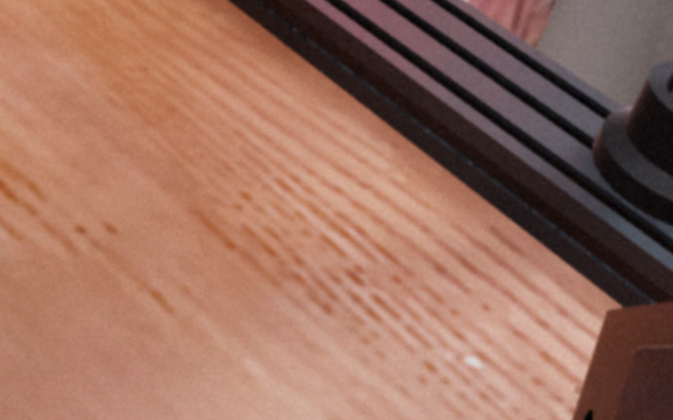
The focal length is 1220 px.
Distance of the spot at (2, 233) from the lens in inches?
roughly 12.6 inches

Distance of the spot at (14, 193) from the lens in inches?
roughly 13.2 inches

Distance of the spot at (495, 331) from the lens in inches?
roughly 13.5 inches

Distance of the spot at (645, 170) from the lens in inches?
roughly 14.4 inches

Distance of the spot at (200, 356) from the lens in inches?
roughly 12.0 inches

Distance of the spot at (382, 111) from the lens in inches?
roughly 16.0 inches

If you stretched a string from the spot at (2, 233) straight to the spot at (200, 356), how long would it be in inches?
roughly 2.5 inches

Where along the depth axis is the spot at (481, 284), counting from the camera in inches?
roughly 14.0 inches

